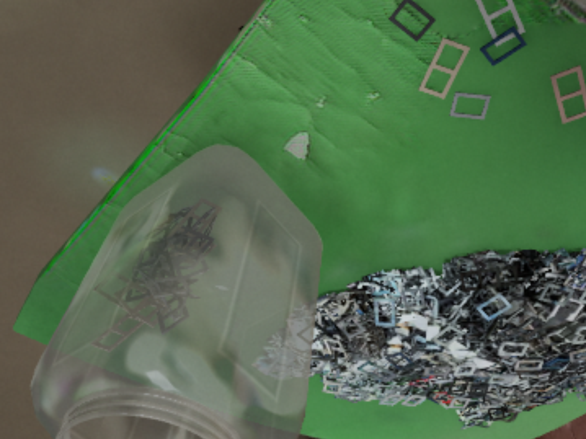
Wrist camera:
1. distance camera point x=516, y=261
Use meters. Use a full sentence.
Along the camera's viewing axis, point x=516, y=261 is 0.41 m out.
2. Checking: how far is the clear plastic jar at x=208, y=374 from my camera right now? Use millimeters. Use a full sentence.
The range from the camera to the clear plastic jar at x=208, y=374 is 256 mm.
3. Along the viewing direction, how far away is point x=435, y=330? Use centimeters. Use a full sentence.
Point x=435, y=330 sits 44 cm from the camera.
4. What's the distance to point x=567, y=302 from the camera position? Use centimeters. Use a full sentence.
Point x=567, y=302 lies at roughly 43 cm from the camera.
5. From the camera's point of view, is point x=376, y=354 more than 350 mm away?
yep
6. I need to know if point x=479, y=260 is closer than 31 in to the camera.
yep
